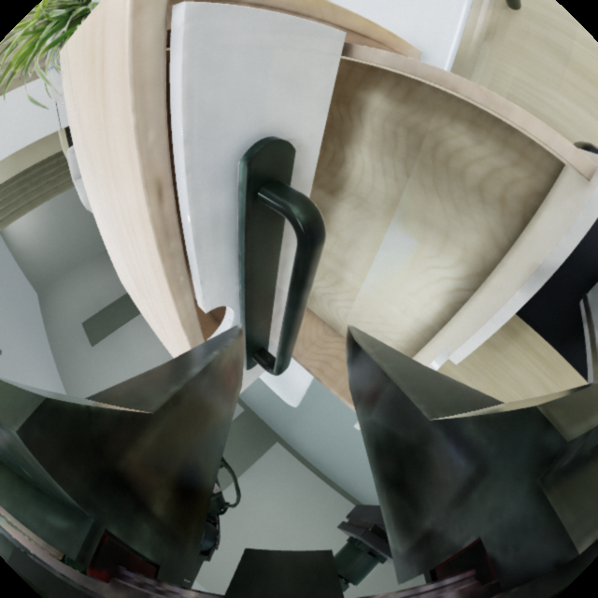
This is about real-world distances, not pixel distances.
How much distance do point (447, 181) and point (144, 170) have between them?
18.5cm

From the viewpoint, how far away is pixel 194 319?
150 mm

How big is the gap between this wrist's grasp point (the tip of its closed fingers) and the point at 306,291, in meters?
0.044

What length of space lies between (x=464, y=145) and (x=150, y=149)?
181 mm

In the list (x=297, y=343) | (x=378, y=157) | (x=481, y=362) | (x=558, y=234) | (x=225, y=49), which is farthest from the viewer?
(x=481, y=362)

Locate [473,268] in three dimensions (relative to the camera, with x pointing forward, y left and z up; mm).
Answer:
(181, -136, 24)

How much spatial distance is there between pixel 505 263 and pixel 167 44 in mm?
220

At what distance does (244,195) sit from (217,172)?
0.017 m

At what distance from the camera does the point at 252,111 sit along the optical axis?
8.2cm

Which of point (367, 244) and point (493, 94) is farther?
point (367, 244)

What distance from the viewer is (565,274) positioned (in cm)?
44.9

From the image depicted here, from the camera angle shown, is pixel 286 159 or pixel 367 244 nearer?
pixel 286 159

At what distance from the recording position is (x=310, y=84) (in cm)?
9.1

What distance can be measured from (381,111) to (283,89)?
11.9 cm

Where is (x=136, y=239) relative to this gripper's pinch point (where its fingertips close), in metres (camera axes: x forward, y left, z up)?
(0.026, 0.083, 0.046)

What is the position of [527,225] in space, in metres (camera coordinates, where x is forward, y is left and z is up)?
(0.133, -0.155, 0.050)

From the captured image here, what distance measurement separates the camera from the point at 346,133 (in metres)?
0.193

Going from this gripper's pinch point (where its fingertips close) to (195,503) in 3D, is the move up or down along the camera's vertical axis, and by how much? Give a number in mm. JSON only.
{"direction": "down", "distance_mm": 34}

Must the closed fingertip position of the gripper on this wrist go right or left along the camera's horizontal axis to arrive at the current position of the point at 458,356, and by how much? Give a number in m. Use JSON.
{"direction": "right", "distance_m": 0.096}

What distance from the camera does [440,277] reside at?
0.207 meters

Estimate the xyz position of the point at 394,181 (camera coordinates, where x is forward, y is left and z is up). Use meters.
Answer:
(0.191, -0.075, 0.092)

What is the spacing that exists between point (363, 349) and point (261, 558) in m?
0.057

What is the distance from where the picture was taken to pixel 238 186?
10.3 cm

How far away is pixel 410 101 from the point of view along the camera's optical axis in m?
0.144

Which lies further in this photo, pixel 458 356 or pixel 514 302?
pixel 458 356

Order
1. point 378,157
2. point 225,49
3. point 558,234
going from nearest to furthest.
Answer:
point 225,49, point 558,234, point 378,157

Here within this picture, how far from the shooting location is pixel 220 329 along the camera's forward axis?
0.179 meters
